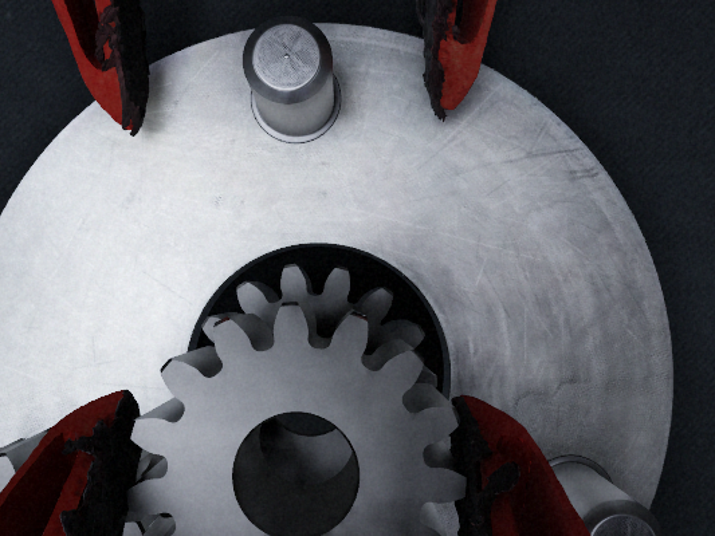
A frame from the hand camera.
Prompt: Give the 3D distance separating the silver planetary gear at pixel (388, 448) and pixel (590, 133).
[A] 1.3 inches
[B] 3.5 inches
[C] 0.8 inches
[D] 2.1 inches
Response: B

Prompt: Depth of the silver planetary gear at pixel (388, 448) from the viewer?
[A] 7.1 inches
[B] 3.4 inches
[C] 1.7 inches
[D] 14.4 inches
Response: B

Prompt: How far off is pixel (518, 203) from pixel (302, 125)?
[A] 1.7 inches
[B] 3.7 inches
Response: A

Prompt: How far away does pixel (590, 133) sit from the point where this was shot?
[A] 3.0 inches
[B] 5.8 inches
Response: B

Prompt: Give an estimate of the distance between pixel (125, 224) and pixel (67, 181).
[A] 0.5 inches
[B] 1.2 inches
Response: A

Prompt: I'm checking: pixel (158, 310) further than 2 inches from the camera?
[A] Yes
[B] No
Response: A

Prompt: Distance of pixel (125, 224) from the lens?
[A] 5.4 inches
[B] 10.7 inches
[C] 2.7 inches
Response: A

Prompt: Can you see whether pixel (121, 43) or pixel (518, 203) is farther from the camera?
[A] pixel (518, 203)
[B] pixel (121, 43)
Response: A

